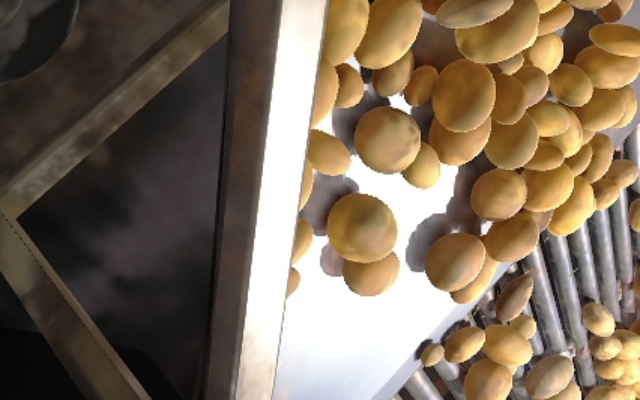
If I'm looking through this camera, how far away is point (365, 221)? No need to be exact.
approximately 17 inches
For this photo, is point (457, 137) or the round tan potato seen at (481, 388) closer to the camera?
point (457, 137)
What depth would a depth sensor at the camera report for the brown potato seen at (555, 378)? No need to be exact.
approximately 30 inches
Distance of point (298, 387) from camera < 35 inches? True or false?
true
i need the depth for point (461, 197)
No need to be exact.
approximately 21 inches
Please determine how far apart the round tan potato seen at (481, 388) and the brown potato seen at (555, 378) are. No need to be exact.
approximately 6 inches
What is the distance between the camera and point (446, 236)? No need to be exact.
approximately 20 inches
